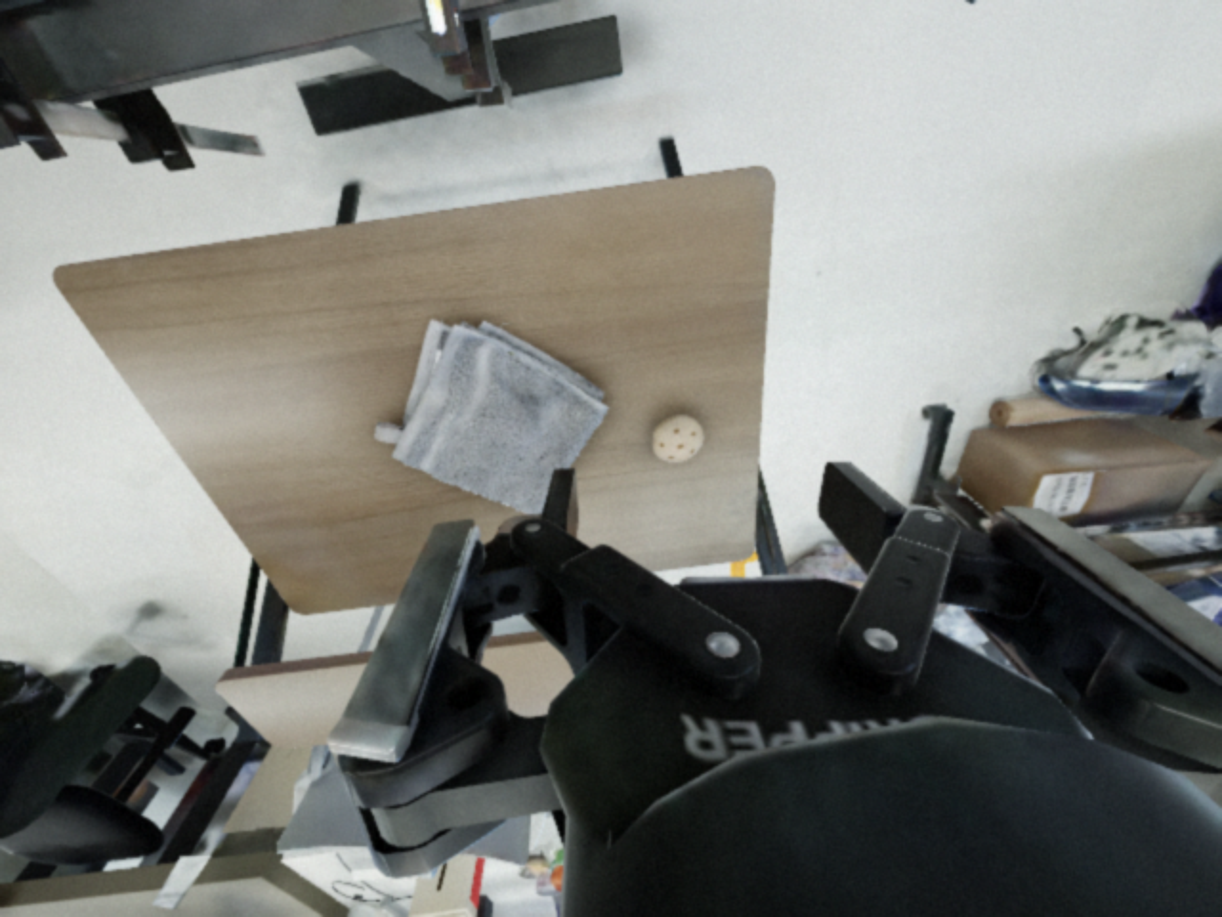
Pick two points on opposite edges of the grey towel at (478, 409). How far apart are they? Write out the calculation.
True size: about 17.9 cm
Edges: (414, 376), (574, 459)
Apparent size = sqrt((574 - 414)^2 + (459 - 376)^2) = 180 px
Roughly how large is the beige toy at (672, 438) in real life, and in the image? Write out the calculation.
True size: about 5.2 cm
Edges: (653, 438), (702, 438)
Apparent size = 702 - 653 = 49 px
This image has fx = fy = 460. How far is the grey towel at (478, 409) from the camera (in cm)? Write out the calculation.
Depth = focal length * true size / apparent size = 460 * 17.9 / 180 = 45.7 cm
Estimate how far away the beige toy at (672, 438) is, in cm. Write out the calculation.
Depth = focal length * true size / apparent size = 460 * 5.2 / 49 = 48.8 cm
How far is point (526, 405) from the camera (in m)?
0.463
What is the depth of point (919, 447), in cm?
137.3
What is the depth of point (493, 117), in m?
0.914
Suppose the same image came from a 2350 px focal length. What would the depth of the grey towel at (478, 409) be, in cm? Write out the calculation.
Depth = focal length * true size / apparent size = 2350 * 17.9 / 180 = 233.7 cm
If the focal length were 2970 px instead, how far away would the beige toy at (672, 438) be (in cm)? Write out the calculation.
Depth = focal length * true size / apparent size = 2970 * 5.2 / 49 = 315.2 cm
